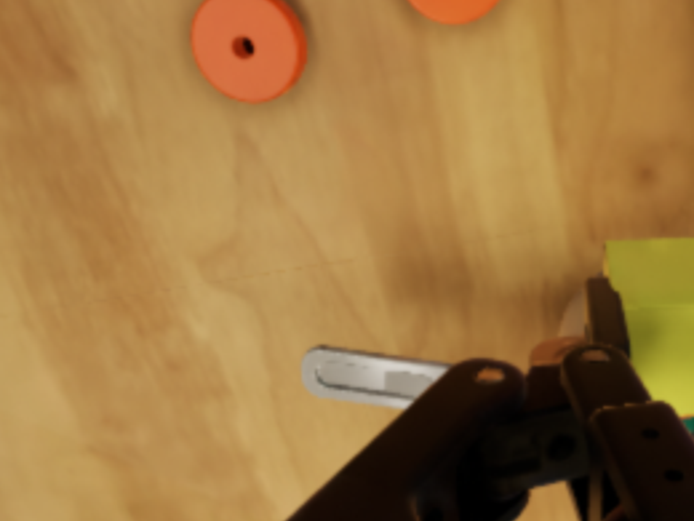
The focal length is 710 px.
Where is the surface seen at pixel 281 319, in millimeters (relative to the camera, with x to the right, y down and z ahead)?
(-25, 25, 307)

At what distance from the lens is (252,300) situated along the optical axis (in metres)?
0.31

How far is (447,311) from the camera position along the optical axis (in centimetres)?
28.8

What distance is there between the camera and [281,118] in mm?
276

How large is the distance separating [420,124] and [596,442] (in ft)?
0.60

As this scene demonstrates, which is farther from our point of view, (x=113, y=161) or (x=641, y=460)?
(x=113, y=161)

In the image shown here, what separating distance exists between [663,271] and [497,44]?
12.6cm

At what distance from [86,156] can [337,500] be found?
0.24 m

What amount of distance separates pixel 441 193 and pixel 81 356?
0.17 m

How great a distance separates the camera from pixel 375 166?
0.27m

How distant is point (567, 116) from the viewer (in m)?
0.25

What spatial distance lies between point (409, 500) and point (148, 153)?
0.748ft

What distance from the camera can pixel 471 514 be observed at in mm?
119

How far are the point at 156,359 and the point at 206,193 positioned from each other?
8.1 centimetres

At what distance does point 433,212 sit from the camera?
0.28m

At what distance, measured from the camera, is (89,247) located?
1.033 ft

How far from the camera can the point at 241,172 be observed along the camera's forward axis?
0.943 feet

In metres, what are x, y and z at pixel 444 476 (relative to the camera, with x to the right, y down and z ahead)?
(0.014, 0.031, 0.101)

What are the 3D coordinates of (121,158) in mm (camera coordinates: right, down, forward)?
(-81, -37, 297)
